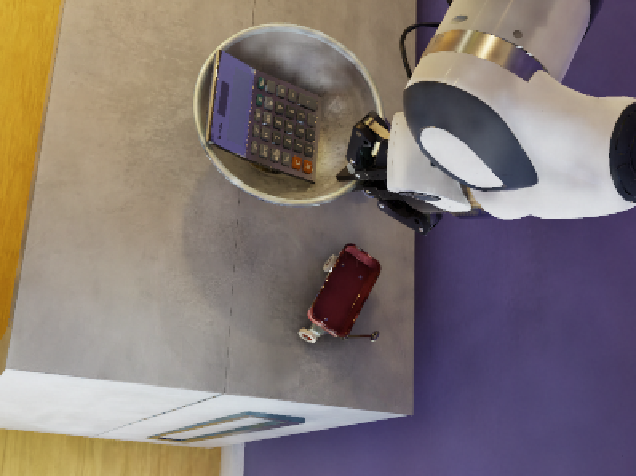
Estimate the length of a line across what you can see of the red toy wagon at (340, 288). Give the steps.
Real size: about 9.4 cm
Endpoints: (338, 336), (342, 249)
Apparent size = sqrt((342 - 338)^2 + (336 - 249)^2) = 87 px
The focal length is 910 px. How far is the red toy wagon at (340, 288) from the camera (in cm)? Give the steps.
Depth = focal length * real size / apparent size = 910 * 9.4 / 87 = 98.3 cm
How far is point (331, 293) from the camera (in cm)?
99.0
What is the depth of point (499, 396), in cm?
93.0
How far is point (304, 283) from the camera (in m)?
1.01
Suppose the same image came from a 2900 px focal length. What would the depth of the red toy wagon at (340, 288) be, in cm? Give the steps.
Depth = focal length * real size / apparent size = 2900 * 9.4 / 87 = 313.3 cm
